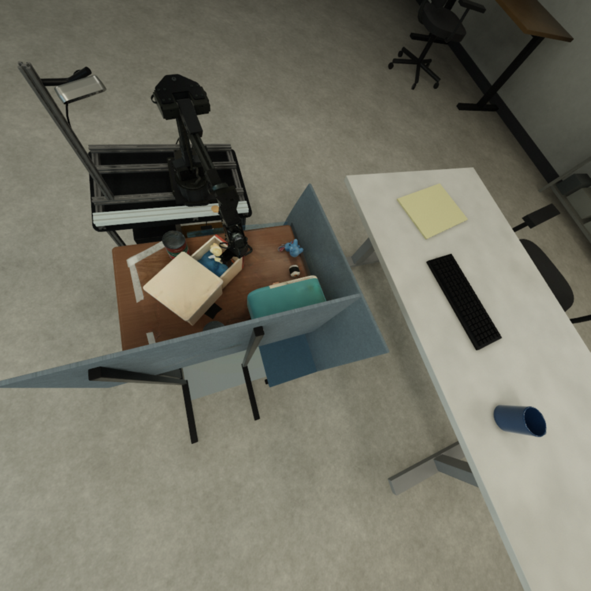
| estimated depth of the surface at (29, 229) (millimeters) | 1344 |
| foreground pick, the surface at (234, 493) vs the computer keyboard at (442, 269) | computer keyboard at (442, 269) |
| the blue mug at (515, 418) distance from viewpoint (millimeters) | 725 |
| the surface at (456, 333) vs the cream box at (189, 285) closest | cream box at (189, 285) |
